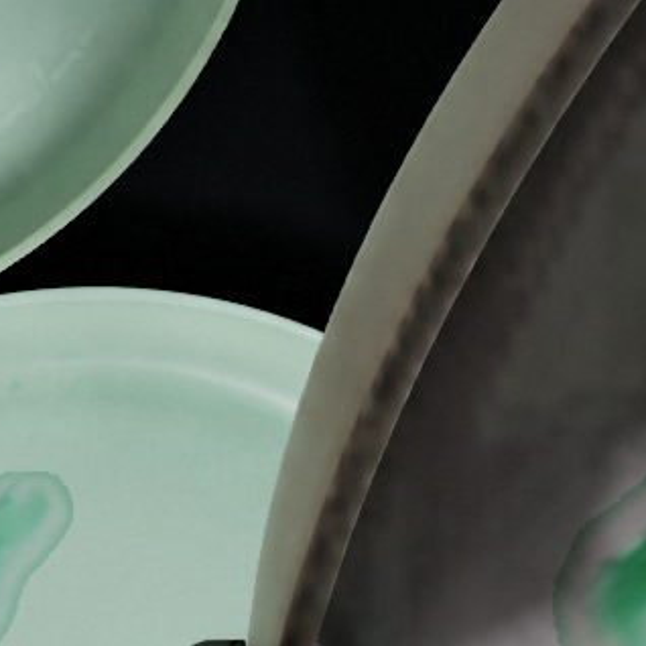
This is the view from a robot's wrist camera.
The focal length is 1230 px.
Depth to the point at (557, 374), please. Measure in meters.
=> approx. 0.096 meters
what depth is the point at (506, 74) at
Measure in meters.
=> approx. 0.066 meters
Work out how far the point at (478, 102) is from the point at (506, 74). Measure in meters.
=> approx. 0.003 meters
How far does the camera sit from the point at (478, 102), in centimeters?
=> approx. 6.8 centimeters
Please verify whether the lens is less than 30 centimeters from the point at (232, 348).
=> yes
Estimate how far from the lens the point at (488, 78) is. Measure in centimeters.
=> approx. 6.9 centimeters
